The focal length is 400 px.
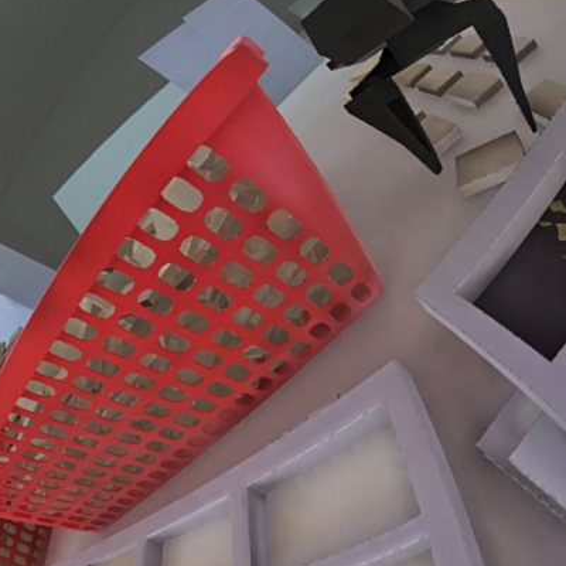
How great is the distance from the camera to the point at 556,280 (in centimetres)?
13.6

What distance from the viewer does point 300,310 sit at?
272 millimetres

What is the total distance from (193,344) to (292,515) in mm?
113

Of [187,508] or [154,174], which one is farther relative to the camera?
[187,508]

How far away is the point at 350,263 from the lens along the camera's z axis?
239 mm

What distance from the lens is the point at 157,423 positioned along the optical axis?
0.855 ft

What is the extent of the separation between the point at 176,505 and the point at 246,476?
0.069 metres

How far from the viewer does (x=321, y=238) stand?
8.69 inches

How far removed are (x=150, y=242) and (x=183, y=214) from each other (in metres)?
0.021

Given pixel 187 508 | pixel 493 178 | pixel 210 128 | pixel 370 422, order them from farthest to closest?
1. pixel 493 178
2. pixel 187 508
3. pixel 370 422
4. pixel 210 128

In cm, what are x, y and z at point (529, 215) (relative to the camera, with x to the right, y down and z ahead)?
(11.1, -3.3, 15.7)

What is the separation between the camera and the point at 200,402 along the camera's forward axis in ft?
0.967

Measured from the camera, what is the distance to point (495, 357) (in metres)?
0.126

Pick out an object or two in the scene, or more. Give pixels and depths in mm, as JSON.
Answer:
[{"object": "beige tile", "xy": [495, 153], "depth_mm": 241}, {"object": "red basket", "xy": [275, 167], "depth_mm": 187}]

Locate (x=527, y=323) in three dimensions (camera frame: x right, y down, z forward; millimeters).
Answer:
(96, 13, 137)

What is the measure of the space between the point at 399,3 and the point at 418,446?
0.186 metres

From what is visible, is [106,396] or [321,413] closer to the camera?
[321,413]

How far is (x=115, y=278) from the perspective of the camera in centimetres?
26.7
